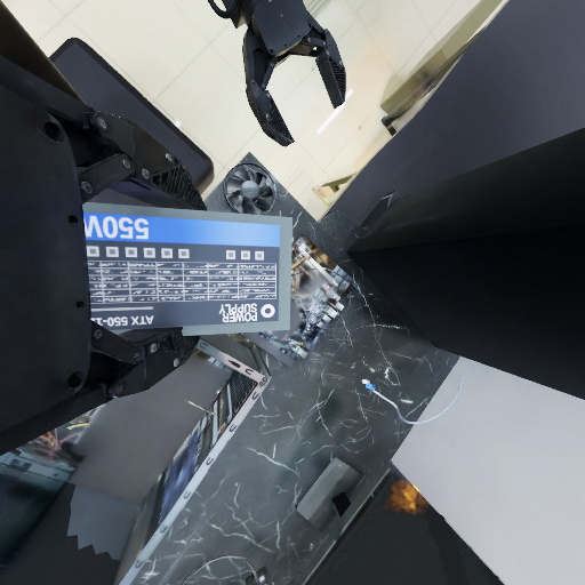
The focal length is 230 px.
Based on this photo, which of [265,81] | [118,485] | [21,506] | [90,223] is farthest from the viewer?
[118,485]

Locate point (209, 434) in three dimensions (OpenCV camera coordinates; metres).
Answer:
(-0.149, 0.255, 0.413)

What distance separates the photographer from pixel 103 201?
2.834 feet

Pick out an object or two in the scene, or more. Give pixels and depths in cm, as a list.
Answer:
- black cooling fan [245,198]: 42.9 cm

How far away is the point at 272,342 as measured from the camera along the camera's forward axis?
0.533m

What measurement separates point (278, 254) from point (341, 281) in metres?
0.434

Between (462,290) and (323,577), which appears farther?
(323,577)

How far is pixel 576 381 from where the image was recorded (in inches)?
15.35

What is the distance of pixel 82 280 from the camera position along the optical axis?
0.068 metres

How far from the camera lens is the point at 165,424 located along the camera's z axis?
48.1 centimetres

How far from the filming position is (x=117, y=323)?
0.134 metres

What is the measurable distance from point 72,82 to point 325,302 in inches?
45.49

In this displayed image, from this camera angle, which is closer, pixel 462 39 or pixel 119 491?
pixel 119 491

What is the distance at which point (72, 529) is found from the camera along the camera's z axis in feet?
1.268

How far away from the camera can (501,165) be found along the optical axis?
14.47 inches

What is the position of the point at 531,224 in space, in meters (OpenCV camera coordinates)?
(0.254, -0.072, 0.245)

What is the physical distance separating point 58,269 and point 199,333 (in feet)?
0.306

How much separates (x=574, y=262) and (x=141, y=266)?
393mm
